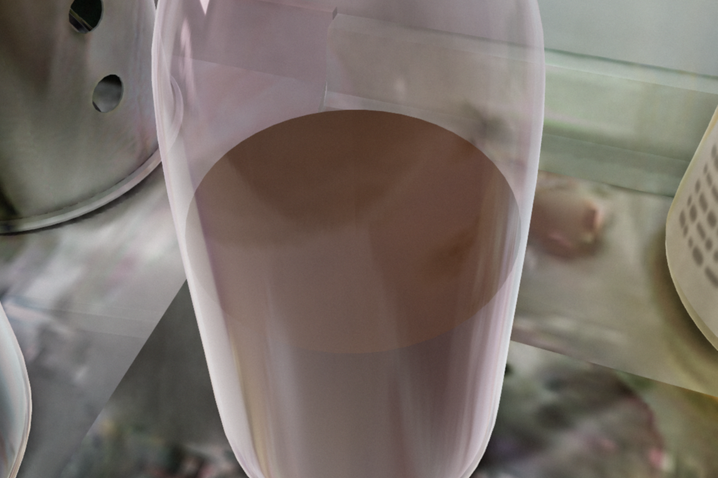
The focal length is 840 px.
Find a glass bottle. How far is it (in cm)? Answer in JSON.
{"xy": [326, 170], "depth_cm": 11.8}
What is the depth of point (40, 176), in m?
0.258
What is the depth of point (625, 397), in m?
0.211
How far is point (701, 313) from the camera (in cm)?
21.4
